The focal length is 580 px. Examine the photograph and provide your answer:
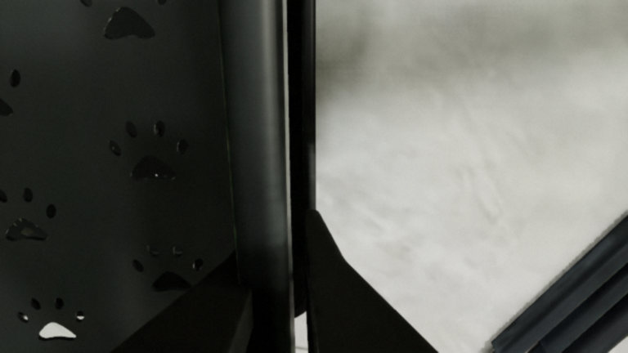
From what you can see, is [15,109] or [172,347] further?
[15,109]

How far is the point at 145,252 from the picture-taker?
0.688ft

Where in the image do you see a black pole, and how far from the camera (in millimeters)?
(607, 262), 605 millimeters

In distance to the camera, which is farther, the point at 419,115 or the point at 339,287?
the point at 419,115

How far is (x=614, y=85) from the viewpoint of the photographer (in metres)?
0.538

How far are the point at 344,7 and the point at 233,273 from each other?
42.6 centimetres

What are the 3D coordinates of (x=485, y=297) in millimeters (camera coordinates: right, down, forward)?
(193, 137, 661)

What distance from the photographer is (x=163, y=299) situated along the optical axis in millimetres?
220

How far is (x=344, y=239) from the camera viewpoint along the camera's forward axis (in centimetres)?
62.3

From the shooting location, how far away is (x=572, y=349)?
2.185 feet

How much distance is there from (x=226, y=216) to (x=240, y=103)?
0.117 metres

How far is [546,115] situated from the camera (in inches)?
21.78

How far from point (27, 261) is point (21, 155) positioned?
1.73 inches

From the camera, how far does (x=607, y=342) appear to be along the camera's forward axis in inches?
25.43

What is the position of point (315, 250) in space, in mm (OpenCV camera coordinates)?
(0, 16, 126)

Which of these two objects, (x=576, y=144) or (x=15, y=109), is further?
(x=576, y=144)

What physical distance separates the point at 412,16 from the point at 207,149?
0.365 m

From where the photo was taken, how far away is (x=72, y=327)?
8.91 inches
